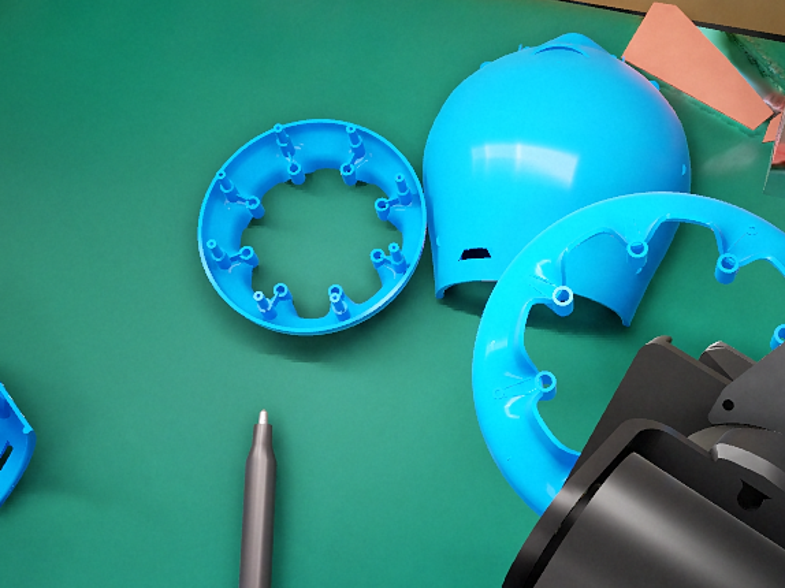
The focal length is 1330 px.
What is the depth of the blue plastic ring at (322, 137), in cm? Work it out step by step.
Real size ≈ 11.2 cm
Edge pixels: (198, 226), (426, 226)
Size in the image = 426 - 198 = 228 px
Depth = focal length · real size / size in the image = 1330 · 11.2 / 228 = 65.3 cm
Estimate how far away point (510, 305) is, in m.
0.506
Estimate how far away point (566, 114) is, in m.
0.612
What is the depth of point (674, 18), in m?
0.679
